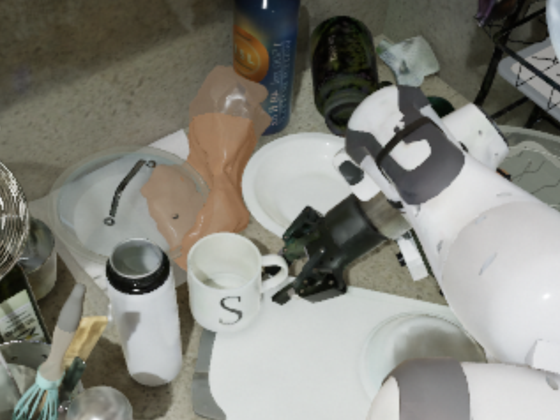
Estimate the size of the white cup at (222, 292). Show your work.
Actual size ≈ 13.3 cm
Edge pixels: (204, 328), (250, 240)
Size in pixels = √((250 - 204)² + (328 - 240)²) = 99 px
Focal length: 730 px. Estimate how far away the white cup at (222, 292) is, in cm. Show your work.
Distance = focal length · actual size / size in pixels = 730 · 13.3 / 99 = 98.1 cm
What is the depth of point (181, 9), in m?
1.01
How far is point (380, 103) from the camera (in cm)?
72.6
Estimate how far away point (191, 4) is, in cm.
101.4
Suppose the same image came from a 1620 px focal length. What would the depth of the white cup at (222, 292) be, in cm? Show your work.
Distance = focal length · actual size / size in pixels = 1620 · 13.3 / 99 = 217.6 cm
